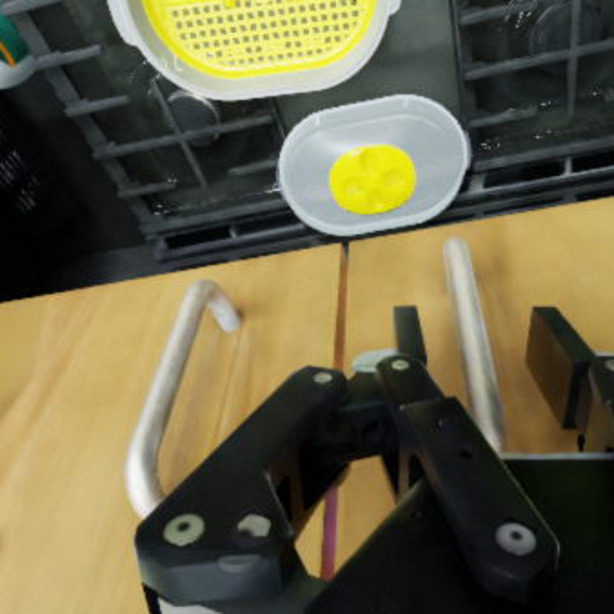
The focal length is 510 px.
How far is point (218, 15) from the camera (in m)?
0.534
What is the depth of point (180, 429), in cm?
20.5
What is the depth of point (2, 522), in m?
0.192
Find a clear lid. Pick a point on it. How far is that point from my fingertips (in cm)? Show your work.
Where the fingertips would meet: at (472, 336), depth: about 17.0 cm
Clear lid: at (327, 144), depth: about 61.4 cm
Ahead = object depth - fingertip depth = 61.4 - 17.0 = 44.4 cm
Right of the fingertips: about -8.4 cm
Down from the fingertips: about -21.2 cm
Total distance = sqrt(ahead^2 + right^2 + down^2) = sqrt(44.4^2 + (-8.4)^2 + (-21.2)^2) = 49.9 cm
